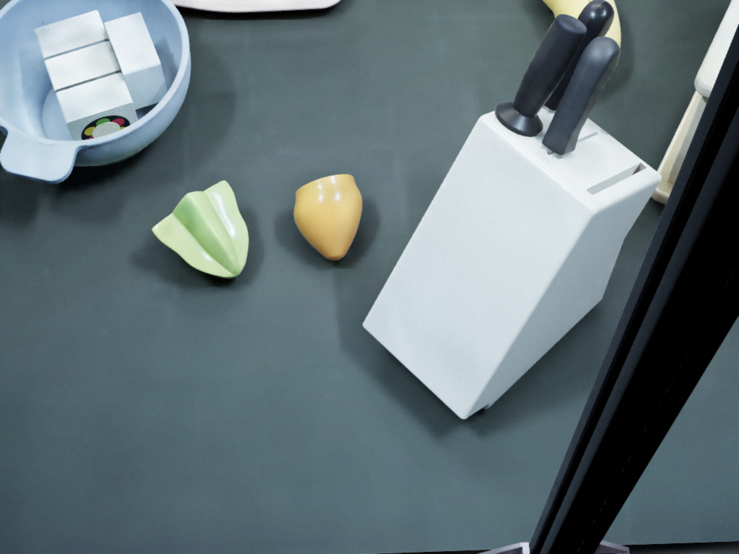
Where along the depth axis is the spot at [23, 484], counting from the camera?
59.4 cm.
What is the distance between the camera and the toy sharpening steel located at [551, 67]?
50.8 cm.
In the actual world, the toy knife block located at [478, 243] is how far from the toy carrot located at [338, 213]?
10.7 cm.
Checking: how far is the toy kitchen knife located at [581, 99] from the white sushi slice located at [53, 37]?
31.6 cm.
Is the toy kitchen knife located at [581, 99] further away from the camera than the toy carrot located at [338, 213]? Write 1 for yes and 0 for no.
0
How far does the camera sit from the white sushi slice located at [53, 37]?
66.2 cm.
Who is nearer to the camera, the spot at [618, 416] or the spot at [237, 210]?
The spot at [618, 416].
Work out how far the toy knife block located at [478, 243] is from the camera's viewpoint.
54.7 cm.
